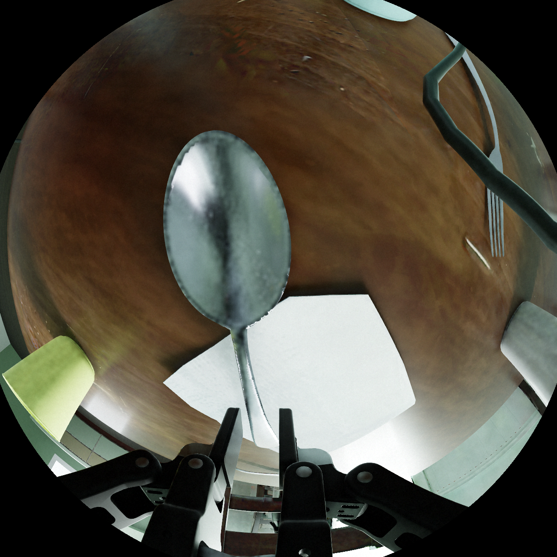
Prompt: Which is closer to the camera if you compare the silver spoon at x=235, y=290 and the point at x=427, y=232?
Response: silver spoon at x=235, y=290

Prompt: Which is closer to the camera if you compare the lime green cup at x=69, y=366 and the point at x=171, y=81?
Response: point at x=171, y=81

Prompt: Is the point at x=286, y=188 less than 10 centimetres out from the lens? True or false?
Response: true

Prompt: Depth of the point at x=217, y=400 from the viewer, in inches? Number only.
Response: 4.7

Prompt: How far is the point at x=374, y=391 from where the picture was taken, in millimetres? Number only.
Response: 129

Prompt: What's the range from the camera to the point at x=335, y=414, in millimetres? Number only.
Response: 133

